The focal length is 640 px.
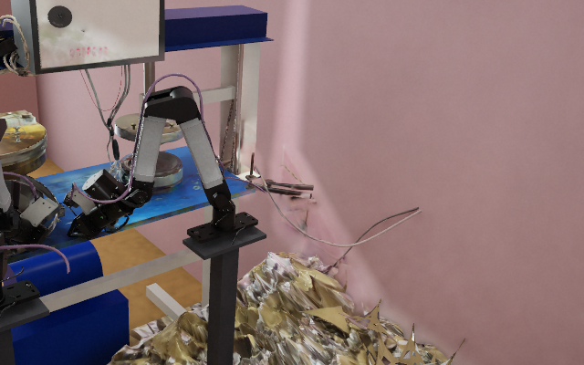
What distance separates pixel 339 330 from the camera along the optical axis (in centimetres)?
210.8

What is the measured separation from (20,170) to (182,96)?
18.22 inches

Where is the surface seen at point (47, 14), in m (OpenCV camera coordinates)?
(-0.557, -0.384, 1.462)

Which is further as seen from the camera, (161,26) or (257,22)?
(257,22)

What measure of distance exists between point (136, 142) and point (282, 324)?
0.755 meters

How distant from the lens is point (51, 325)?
217.7cm

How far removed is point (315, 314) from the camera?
2.165 m

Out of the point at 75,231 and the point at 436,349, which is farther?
the point at 436,349

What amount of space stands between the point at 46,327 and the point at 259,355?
0.748 meters

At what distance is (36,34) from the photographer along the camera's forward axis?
1.464m

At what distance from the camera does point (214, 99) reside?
2.114 metres

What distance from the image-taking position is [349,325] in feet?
6.736

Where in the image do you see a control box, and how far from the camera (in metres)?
[18, 11], 1.491 metres

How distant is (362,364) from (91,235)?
2.922 feet

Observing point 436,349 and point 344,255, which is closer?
point 436,349

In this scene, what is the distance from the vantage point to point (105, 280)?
2053 mm

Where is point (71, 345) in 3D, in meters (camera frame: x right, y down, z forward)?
(-0.773, 0.571, 2.248)

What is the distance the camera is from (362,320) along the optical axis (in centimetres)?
205.4
